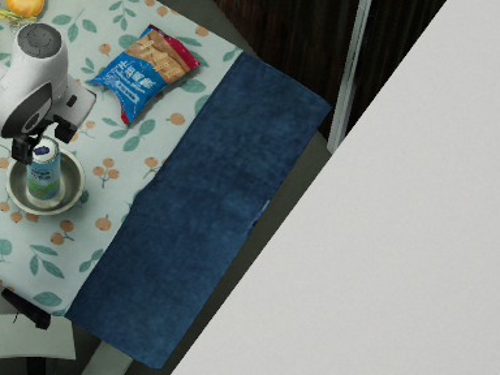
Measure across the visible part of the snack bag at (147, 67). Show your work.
Physical size ≈ 15.2 cm
Endpoints: (117, 95), (178, 40)
Size in pixels = √((178 − 117)² + (95 − 40)²) = 82 px
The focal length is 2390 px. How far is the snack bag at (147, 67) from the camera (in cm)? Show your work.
Depth = focal length × physical size / size in pixels = 2390 × 15.2 / 82 = 443.0 cm
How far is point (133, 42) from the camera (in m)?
4.245
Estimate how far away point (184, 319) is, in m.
4.017
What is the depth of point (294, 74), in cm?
494.6
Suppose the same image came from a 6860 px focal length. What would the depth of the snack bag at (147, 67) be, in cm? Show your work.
Depth = focal length × physical size / size in pixels = 6860 × 15.2 / 82 = 1271.6 cm
